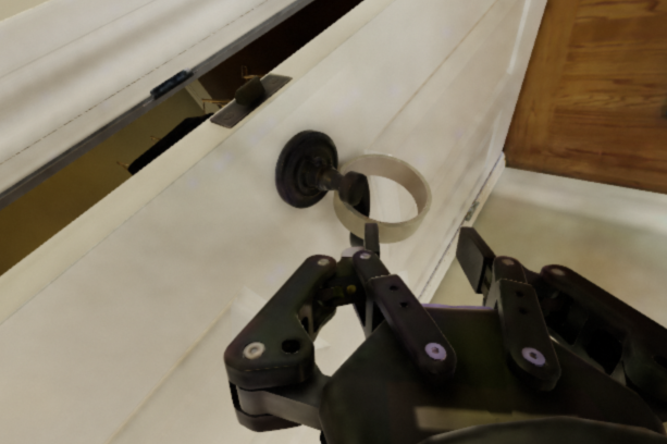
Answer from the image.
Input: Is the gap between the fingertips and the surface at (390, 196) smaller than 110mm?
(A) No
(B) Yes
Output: A
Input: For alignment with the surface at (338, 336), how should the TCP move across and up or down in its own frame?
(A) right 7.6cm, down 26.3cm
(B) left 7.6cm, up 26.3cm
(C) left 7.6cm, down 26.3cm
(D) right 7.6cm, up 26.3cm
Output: C
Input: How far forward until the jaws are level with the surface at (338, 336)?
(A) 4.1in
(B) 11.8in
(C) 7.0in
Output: C
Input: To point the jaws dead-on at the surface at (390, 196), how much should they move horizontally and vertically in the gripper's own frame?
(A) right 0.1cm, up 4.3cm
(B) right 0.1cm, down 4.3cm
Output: B
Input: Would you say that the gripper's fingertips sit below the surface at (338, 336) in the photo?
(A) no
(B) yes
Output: A
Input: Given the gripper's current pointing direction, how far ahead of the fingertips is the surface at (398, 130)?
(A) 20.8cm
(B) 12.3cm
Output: A
